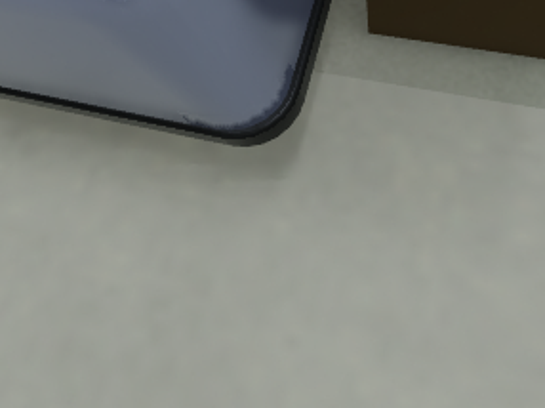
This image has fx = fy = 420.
Operator: camera to the point at (307,31) distance pls
A) 12.8 in B) 56.8 in C) 27.0 in
Robot: A
Operator: Next, the distance between the point at (20,81) and the point at (456,2).
A) 29.9 in B) 15.9 in
Robot: B
Operator: If I'm looking through this camera, how far away is the point at (80,75)?
A) 2.0 in B) 6.2 in C) 11.0 in D) 3.5 in
Robot: C
Operator: Quick sanity check: the point at (20,81) more than 7 in out from the camera?
A) Yes B) No
Robot: A
Operator: Who is nearer to the camera, the point at (303,75) or the point at (456,2)?
A) the point at (456,2) B) the point at (303,75)
Robot: B
Operator: the camera and the point at (86,105) less than 11 in apart?
A) Yes B) No
Robot: B
Operator: Can you estimate how far the point at (218,132) is from the point at (86,105)?
A) 2.8 in B) 4.7 in
Robot: B
Operator: The point at (303,75) from the point at (307,31), distance?
A) 1.5 in B) 1.0 in
Robot: A
